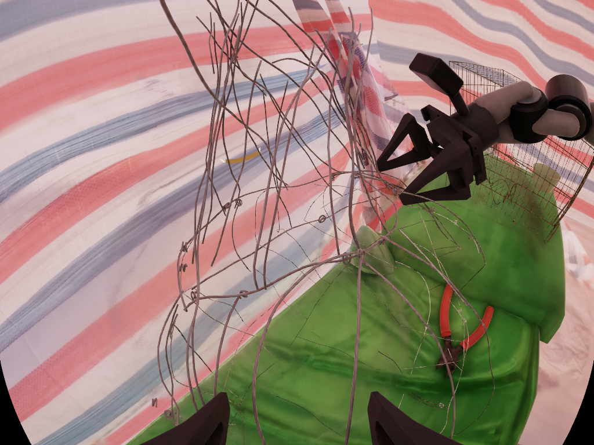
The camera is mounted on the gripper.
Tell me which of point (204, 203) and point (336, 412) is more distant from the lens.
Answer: point (336, 412)
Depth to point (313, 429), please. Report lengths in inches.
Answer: 11.3 inches
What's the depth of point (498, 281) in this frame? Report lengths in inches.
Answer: 15.0 inches
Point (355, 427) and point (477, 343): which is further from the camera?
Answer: point (477, 343)
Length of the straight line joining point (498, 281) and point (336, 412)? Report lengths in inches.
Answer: 14.0 inches
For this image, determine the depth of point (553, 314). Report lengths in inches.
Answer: 12.2 inches
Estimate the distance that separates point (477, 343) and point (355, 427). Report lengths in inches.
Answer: 9.6 inches
